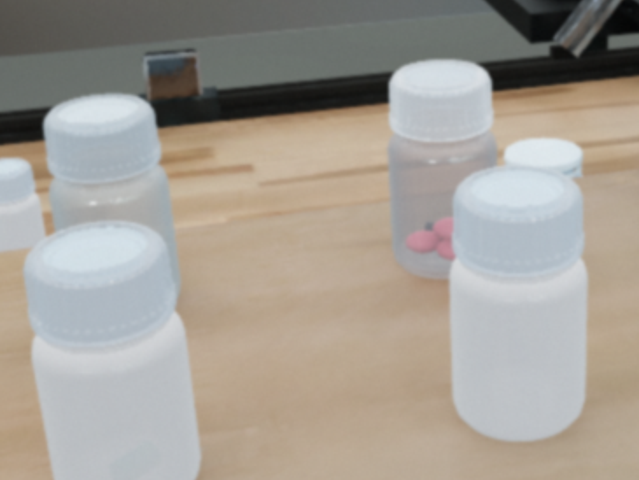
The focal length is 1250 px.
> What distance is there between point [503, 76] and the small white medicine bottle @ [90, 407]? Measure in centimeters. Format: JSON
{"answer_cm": 75.9}
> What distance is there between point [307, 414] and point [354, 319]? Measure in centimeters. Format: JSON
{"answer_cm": 5.0}
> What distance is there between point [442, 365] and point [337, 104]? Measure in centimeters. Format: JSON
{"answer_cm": 64.9}
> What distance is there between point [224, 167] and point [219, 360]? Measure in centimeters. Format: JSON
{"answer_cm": 53.6}
